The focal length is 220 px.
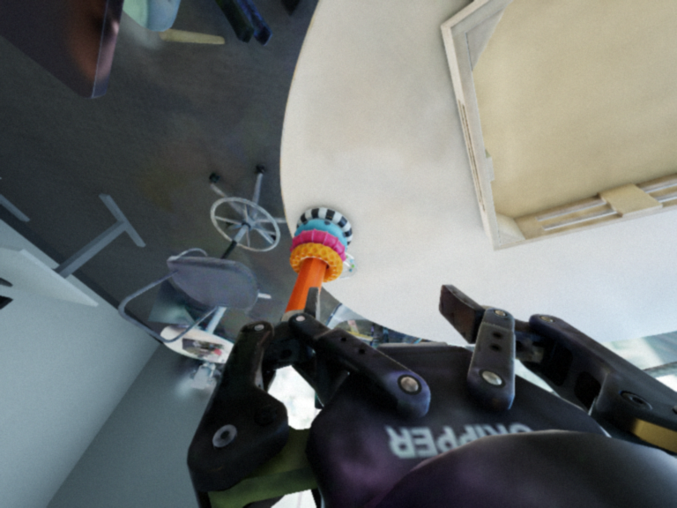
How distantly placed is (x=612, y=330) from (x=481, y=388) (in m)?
0.77

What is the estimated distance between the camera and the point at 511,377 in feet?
0.22

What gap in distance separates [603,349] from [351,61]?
1.013 feet

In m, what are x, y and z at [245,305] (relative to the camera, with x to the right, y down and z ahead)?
(-0.615, 0.341, 1.459)

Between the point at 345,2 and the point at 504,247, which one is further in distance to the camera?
the point at 504,247

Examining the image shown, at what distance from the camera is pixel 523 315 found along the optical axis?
535 millimetres

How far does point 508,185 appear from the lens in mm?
311

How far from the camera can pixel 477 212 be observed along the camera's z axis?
353mm

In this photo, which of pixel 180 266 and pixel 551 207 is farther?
pixel 180 266

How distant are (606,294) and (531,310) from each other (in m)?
0.12

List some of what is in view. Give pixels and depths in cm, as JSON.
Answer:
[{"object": "pink ring", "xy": [332, 241], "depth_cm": 34.8}, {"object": "orange ring", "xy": [310, 250], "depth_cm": 33.1}, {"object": "high chair", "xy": [208, 288], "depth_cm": 136.7}]

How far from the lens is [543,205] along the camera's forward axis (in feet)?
1.06

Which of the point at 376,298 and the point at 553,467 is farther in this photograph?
the point at 376,298

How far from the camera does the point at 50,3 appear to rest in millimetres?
228

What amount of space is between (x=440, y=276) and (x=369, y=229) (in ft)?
0.65

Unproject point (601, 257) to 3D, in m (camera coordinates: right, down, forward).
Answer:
(0.454, 0.007, 0.380)

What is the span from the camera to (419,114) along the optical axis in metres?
0.27

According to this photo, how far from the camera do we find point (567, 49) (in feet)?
0.69
